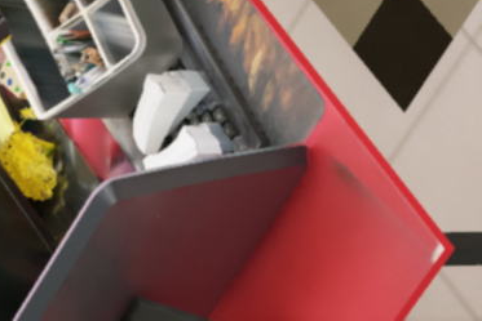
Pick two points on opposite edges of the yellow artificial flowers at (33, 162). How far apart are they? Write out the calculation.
Actual size ≈ 9.3 cm
Edges: (13, 132), (52, 189)
Size in the image = √((52 - 13)² + (189 - 132)²) = 69 px
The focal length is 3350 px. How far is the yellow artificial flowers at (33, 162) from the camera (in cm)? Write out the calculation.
Distance = focal length × actual size / size in the image = 3350 × 9.3 / 69 = 451.5 cm
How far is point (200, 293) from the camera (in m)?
4.19
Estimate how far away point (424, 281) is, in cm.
401.6
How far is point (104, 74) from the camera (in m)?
4.26
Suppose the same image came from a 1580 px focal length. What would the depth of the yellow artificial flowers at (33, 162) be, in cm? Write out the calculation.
Distance = focal length × actual size / size in the image = 1580 × 9.3 / 69 = 213.0 cm
